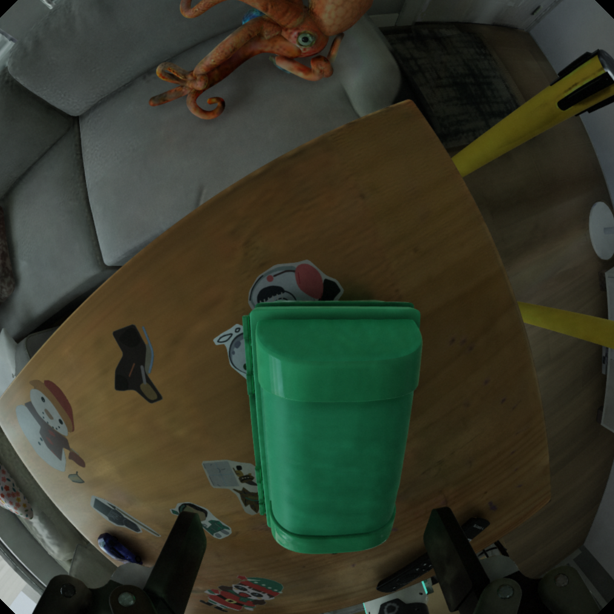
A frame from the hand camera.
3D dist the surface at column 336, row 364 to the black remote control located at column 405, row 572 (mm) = 329
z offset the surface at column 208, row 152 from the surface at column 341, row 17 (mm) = 225
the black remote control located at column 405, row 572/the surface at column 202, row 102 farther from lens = surface at column 202, row 102
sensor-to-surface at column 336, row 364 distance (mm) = 97
